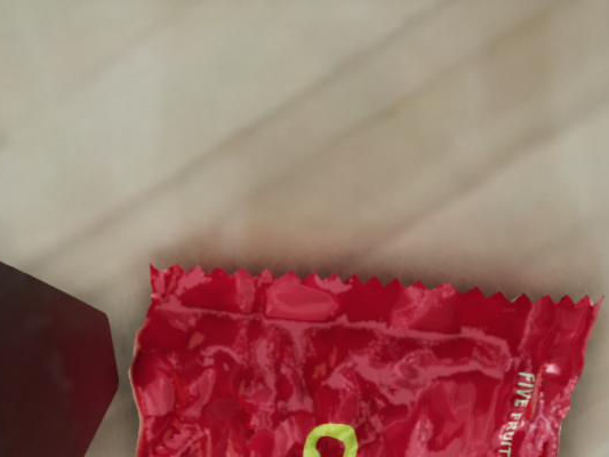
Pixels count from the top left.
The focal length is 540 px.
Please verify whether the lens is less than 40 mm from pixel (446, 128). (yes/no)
No.

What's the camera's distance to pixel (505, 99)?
Maybe 77 mm.

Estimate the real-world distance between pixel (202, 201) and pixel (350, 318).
Roughly 27 mm in a straight line.

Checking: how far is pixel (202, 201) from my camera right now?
Depth: 81 mm.

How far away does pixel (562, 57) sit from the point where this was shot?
Estimated at 76 mm.

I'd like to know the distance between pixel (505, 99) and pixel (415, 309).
About 32 mm.

